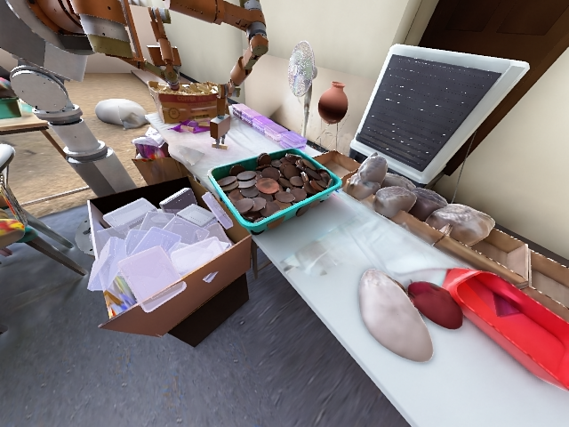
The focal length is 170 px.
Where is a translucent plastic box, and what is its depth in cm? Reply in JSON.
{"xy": [148, 286], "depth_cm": 44.4}
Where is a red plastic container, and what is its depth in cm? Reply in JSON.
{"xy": [476, 291], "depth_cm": 55.9}
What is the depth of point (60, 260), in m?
1.006
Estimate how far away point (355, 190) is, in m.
0.806
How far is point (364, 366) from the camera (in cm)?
40.9
